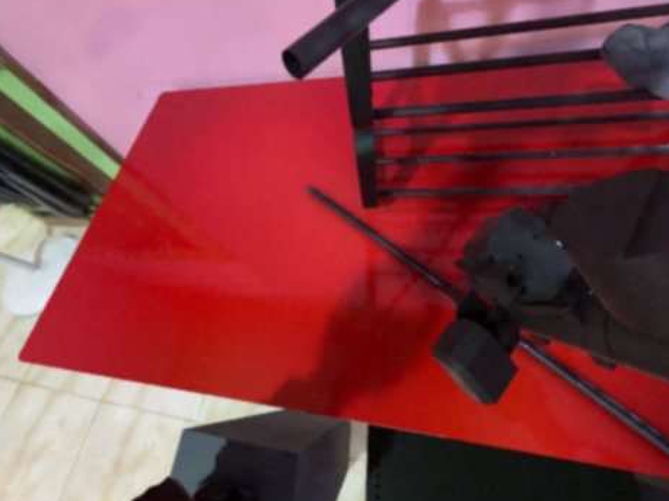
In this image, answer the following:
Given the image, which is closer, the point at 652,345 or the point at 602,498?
the point at 652,345

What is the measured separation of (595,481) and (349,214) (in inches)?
22.13

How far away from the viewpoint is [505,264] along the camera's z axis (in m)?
0.210

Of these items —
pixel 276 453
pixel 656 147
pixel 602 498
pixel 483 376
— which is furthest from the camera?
pixel 602 498

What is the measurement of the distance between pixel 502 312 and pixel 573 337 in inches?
1.97

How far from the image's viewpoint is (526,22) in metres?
0.304

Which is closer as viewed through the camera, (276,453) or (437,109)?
(437,109)

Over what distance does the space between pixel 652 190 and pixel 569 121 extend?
1.205 ft

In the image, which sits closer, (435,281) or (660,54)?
(660,54)

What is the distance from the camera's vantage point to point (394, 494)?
1.823 ft

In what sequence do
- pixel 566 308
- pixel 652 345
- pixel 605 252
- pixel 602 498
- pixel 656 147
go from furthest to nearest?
pixel 602 498, pixel 656 147, pixel 566 308, pixel 652 345, pixel 605 252

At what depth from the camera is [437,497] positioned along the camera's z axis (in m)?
0.549

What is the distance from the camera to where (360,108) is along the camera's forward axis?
0.240 meters

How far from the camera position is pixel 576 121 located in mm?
422

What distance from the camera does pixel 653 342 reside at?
0.597ft

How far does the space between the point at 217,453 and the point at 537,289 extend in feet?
1.163

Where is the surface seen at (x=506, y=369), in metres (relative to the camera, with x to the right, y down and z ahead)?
(0.131, 0.088, 0.253)

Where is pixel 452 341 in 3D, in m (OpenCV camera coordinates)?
(0.090, 0.067, 0.248)

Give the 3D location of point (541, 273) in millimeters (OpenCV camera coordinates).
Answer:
(142, 12, 221)

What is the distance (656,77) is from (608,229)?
0.208m

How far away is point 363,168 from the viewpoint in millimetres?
313

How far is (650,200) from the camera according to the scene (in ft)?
0.473

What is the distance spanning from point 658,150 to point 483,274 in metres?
0.376
